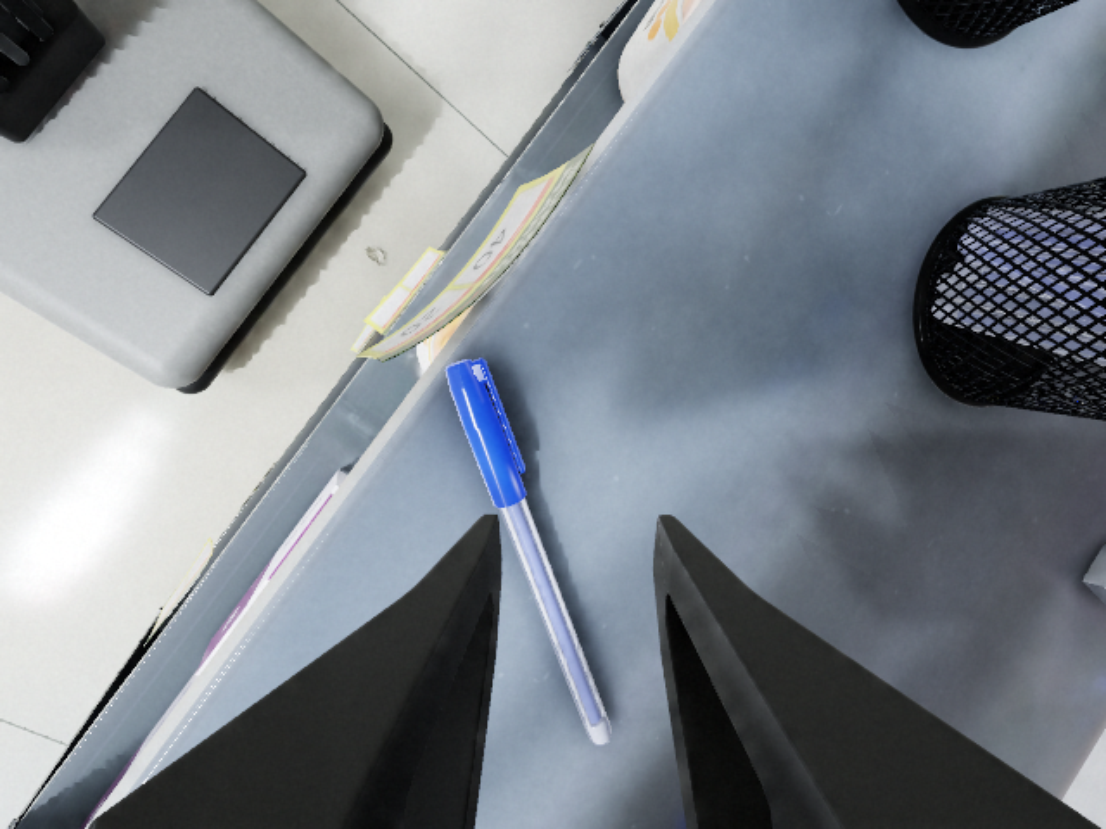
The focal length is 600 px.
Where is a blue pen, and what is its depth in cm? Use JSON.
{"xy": [593, 719], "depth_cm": 20.1}
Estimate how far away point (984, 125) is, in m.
0.229
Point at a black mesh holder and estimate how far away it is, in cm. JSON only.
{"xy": [954, 377], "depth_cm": 22.8}
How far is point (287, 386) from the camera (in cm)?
98.2
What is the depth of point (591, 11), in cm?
105.1
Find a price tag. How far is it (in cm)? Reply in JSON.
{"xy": [517, 239], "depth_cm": 20.9}
